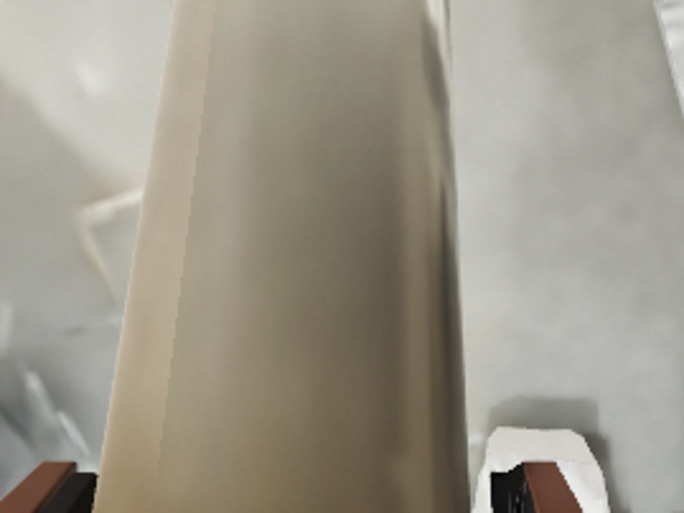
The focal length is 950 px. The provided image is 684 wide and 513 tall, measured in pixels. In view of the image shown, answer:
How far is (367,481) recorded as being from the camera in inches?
3.65

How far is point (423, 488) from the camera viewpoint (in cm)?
9.7

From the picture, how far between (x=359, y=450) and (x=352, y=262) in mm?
20

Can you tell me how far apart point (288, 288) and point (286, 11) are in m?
0.037

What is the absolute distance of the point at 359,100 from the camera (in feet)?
0.365

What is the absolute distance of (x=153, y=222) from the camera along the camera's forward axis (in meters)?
0.111

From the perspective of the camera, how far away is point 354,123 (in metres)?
0.110

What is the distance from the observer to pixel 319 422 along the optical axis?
93mm

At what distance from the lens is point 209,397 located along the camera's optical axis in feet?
0.311

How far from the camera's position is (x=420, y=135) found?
116 mm

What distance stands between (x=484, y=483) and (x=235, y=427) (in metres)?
0.322

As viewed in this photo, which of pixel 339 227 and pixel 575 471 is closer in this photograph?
pixel 339 227

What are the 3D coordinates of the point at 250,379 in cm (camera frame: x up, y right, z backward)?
(-1.2, -0.9, -9.5)

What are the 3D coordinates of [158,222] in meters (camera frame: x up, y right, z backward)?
(0.004, -0.021, -0.110)

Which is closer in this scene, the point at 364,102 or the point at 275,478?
the point at 275,478

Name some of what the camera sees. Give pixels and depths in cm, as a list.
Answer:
- capped cylinder (324,488): 9.1 cm

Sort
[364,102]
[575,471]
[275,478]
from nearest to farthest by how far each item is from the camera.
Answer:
[275,478], [364,102], [575,471]
